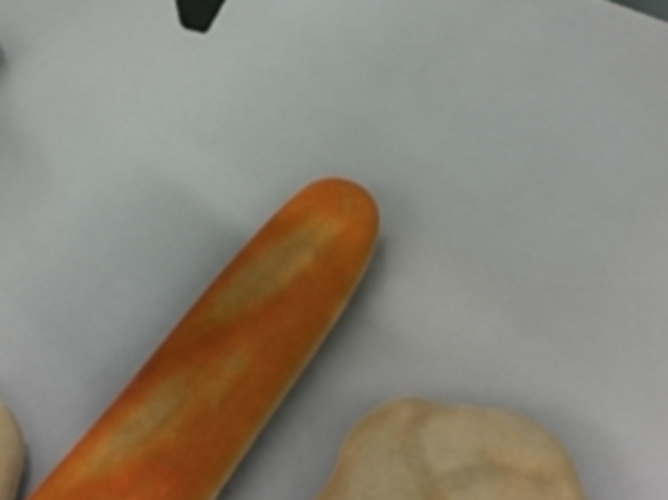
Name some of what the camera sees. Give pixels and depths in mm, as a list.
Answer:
- orange brown baguette [135, 493]: 336 mm

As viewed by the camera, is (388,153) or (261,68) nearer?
(388,153)

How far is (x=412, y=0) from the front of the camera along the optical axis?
54.3cm

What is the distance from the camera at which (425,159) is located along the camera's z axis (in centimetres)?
46.5

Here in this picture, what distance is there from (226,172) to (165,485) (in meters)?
0.189

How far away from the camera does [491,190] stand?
1.470ft

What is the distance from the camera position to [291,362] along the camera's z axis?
37.8cm

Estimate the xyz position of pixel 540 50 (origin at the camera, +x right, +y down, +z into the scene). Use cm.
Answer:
(11.5, -11.2, 50.3)

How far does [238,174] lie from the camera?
47.5 cm

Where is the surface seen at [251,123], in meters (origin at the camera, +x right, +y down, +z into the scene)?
(-0.046, -0.072, 0.497)

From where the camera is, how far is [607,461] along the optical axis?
36.3 centimetres

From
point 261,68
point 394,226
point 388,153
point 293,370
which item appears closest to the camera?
point 293,370

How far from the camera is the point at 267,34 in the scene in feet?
1.779

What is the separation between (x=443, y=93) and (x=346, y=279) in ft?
0.482

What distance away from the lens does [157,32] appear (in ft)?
1.831

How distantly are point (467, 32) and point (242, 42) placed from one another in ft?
0.448

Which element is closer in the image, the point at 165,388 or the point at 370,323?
the point at 165,388

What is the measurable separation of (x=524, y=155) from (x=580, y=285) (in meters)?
0.081
